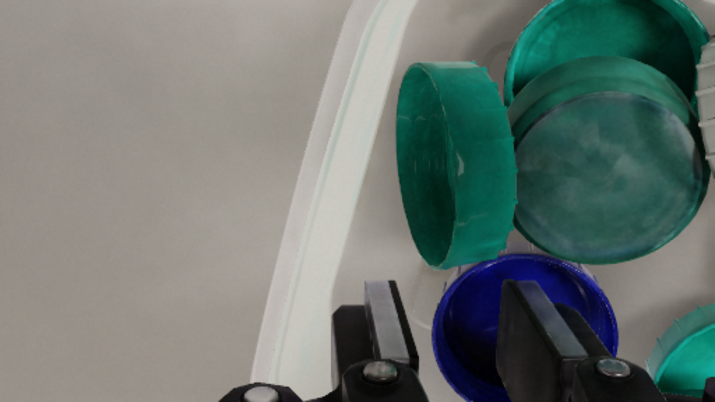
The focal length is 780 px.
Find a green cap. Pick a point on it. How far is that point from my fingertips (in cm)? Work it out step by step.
Where the fingertips would meet: at (445, 327), depth ≈ 16.8 cm
Green cap: at (444, 157), depth ≈ 17.3 cm
Forward = object depth − fingertip depth = 17.3 − 16.8 = 0.5 cm
Right of the fingertips ≈ 0.0 cm
Down from the fingertips ≈ -3.7 cm
Total distance = √(forward² + right² + down²) = √(0.5² + 0.0² + (-3.7)²) = 3.7 cm
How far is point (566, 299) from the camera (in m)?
0.177
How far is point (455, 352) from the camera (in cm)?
18.5
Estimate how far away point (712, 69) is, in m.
0.135
